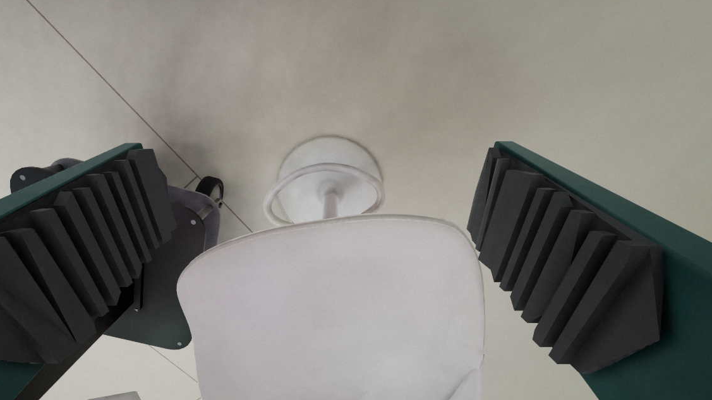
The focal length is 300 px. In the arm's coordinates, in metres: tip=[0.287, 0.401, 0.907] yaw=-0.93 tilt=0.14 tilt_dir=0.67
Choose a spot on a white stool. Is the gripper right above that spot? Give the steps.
White stool: pixel (401, 310)
Spot straight below the gripper: (334, 102)
Offset right in the image ≈ 0.094 m
Offset up in the image ≈ -0.250 m
Image right, in the arm's axes = (cos(yaw), sin(yaw)) = (cos(-0.93), sin(-0.93)) = (0.598, -0.802)
Image up, in the arm's axes = (-sin(yaw), cos(yaw)) = (0.802, 0.598)
Move = offset right × image right + offset up × image up = 0.094 × (0.598, -0.802) + (-0.250) × (0.802, 0.598) = (-0.144, -0.225) m
New position = tip + move = (0.287, 0.401) + (-0.144, -0.225) = (0.143, 0.176) m
Length of the move = √((-0.144)² + (-0.225)²) = 0.267 m
Lined up (within 0.02 m)? 0.267 ≥ 0.02, so no
